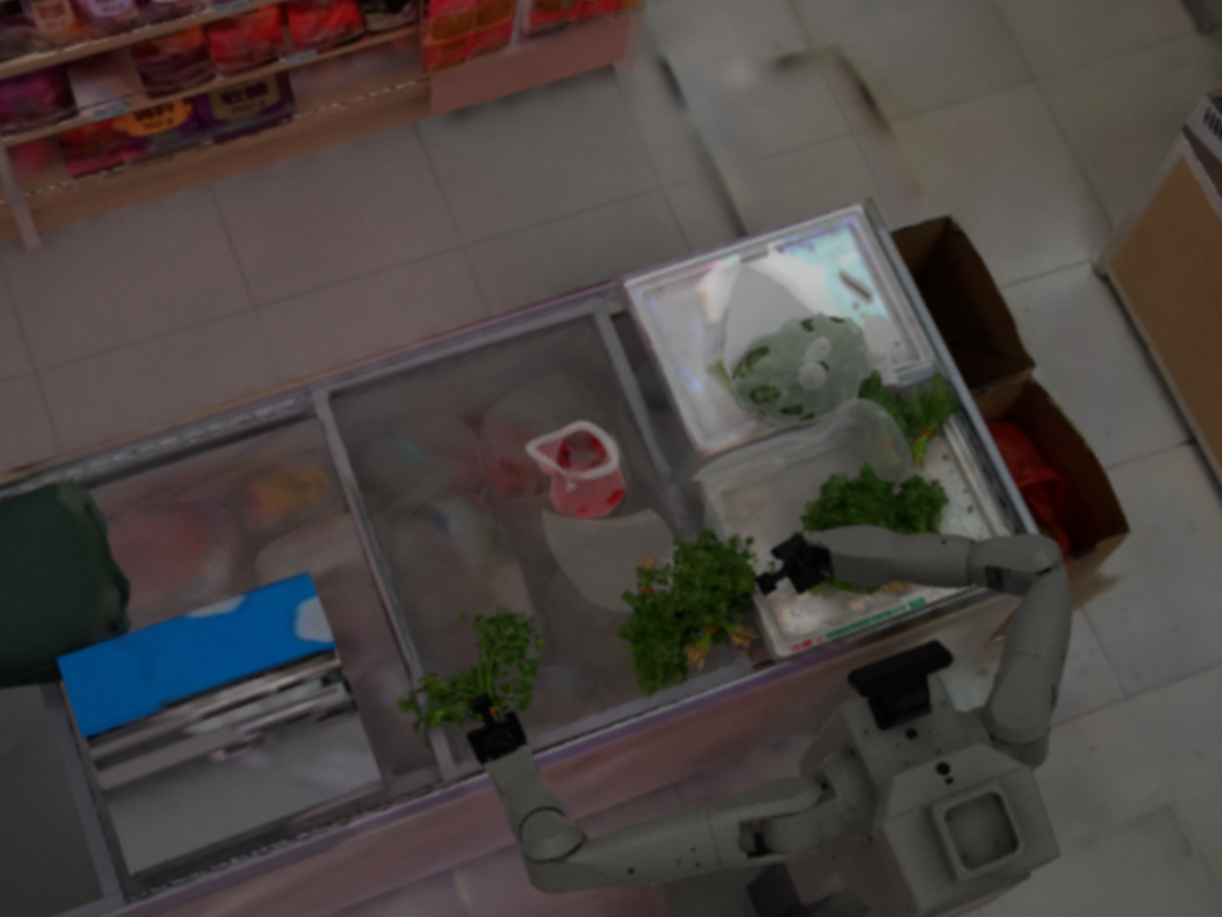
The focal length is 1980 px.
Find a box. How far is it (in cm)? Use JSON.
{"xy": [190, 781], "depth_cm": 392.6}
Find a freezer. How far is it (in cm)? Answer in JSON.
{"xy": [416, 422], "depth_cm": 435.3}
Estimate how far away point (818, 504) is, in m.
4.223
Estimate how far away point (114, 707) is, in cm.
390.3
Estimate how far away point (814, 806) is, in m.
3.347
